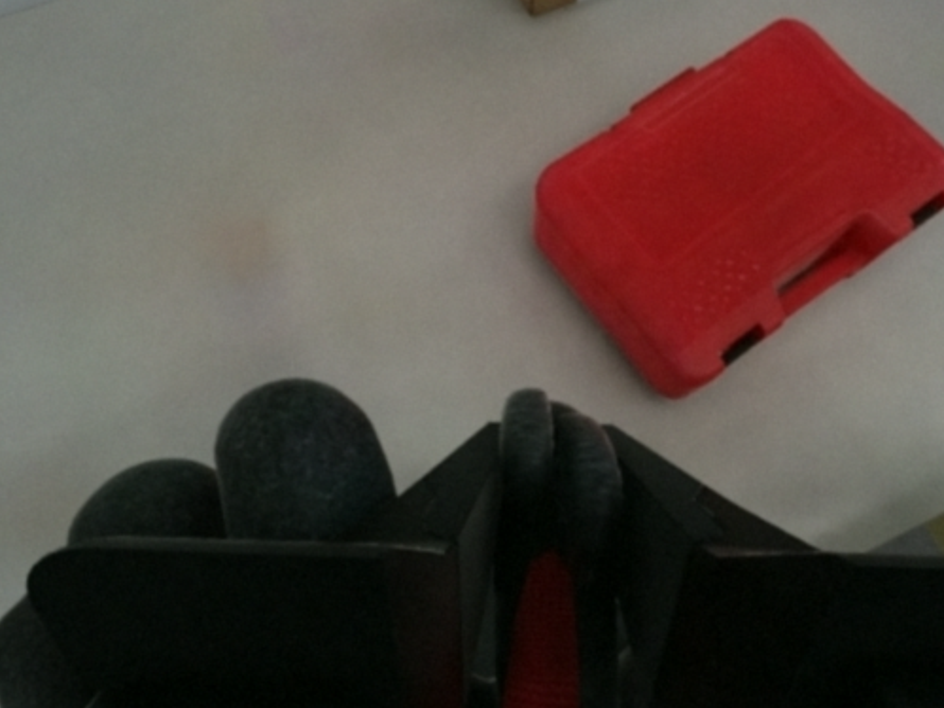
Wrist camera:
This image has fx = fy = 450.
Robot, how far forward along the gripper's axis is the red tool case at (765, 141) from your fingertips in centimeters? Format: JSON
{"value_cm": 31.3}
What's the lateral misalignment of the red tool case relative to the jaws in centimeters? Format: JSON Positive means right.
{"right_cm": 18.1}
